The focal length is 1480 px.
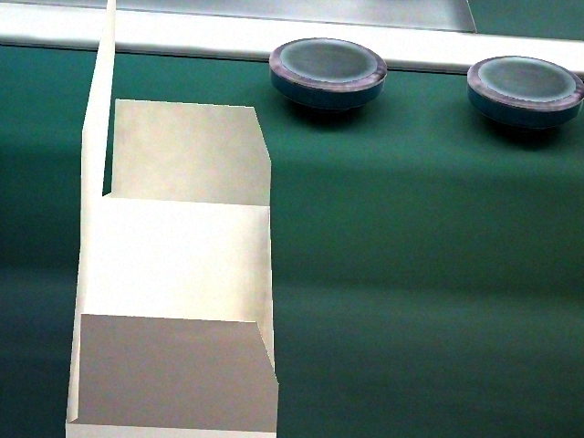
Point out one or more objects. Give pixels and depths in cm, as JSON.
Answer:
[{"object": "white carton", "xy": [160, 344], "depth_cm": 32.1}]

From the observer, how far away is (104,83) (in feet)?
1.19

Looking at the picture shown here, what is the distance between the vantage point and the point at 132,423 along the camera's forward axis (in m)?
0.34

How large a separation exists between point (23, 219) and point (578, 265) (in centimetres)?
21.8

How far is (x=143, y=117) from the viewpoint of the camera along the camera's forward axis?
404 mm

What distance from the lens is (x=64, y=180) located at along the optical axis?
1.989 feet

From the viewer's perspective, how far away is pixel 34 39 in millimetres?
713

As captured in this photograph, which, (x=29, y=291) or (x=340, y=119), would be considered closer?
(x=29, y=291)

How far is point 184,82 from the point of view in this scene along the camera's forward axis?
691 mm

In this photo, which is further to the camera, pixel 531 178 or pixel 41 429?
pixel 531 178

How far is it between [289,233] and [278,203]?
0.076 feet

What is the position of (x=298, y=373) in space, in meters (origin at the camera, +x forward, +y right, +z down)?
(0.508, 0.002, 0.053)

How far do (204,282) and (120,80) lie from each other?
0.879ft

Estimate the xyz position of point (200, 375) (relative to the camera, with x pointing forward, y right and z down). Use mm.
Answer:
(327, -20, 35)

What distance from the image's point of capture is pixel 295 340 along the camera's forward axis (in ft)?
1.72

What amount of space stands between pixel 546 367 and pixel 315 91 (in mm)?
188

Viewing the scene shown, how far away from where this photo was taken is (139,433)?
339mm

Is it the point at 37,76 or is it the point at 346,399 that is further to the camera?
the point at 37,76
